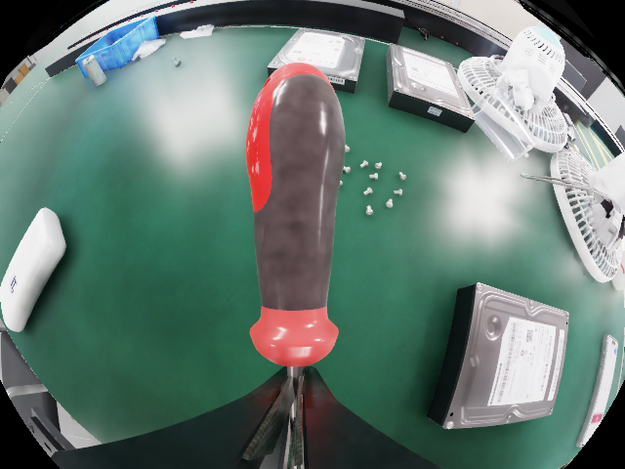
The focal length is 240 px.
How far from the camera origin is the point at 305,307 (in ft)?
0.203

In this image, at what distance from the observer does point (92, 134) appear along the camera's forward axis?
203 millimetres

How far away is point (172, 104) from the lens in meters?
0.216

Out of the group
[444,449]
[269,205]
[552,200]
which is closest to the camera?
[269,205]

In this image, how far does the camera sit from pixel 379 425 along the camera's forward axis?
120mm

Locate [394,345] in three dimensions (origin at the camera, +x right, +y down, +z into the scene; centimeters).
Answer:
(5.5, 7.4, 14.1)

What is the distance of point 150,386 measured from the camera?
4.68 inches

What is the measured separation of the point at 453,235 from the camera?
0.172 m

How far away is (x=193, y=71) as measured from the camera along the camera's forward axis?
24.2 cm

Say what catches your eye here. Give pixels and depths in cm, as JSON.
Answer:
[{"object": "white fan", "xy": [564, 161], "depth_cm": 18.7}, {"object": "silver hard drive", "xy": [508, 366], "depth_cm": 11.0}, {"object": "white case", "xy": [47, 231], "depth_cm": 12.4}]

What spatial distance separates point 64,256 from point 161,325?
0.492 ft

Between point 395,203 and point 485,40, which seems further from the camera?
point 485,40

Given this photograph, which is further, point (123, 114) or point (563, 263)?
point (123, 114)

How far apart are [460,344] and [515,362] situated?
0.055m

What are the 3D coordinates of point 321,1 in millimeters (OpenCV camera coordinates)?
(15, -380, 254)

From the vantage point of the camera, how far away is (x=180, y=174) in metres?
0.181

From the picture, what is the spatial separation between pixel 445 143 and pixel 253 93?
0.213 metres
